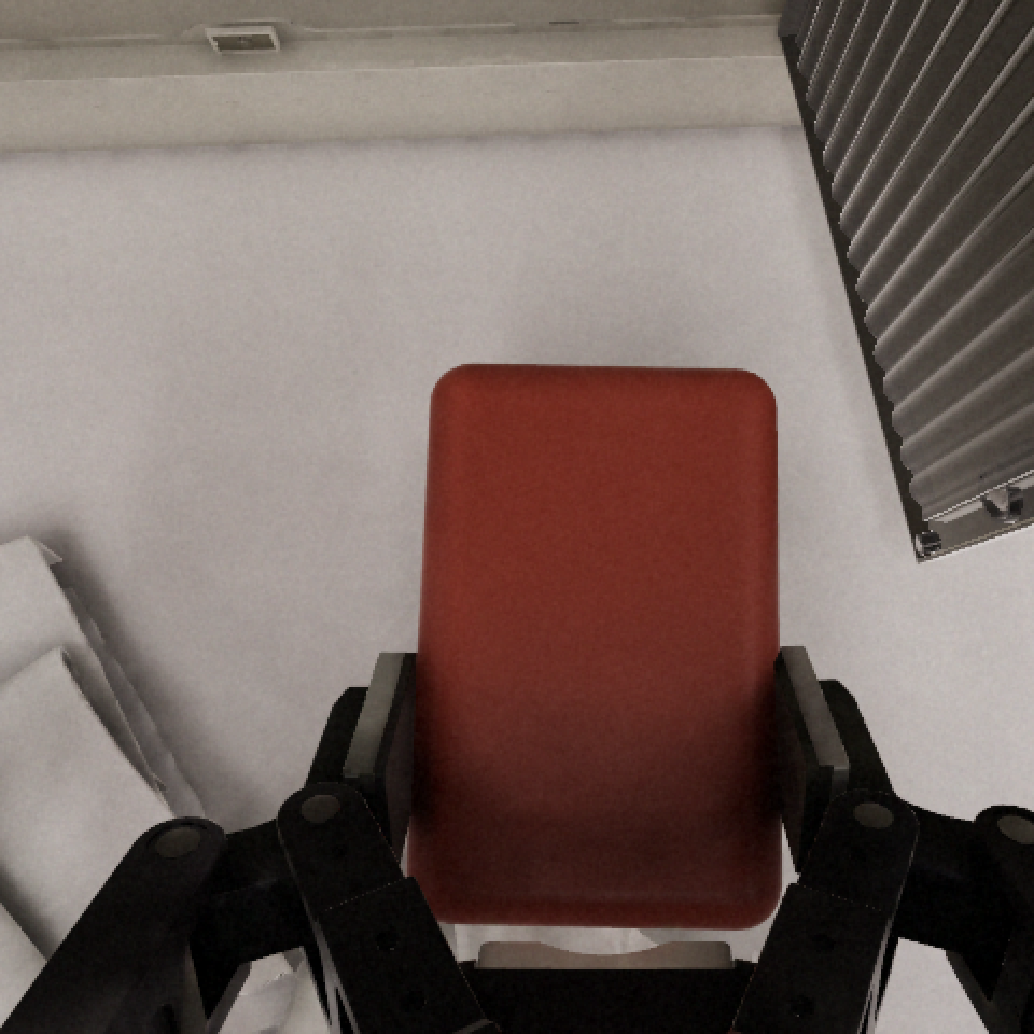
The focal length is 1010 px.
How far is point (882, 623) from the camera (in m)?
0.375
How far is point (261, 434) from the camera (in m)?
0.382
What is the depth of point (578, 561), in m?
0.177
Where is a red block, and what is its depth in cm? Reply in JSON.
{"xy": [625, 688], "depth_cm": 17.3}
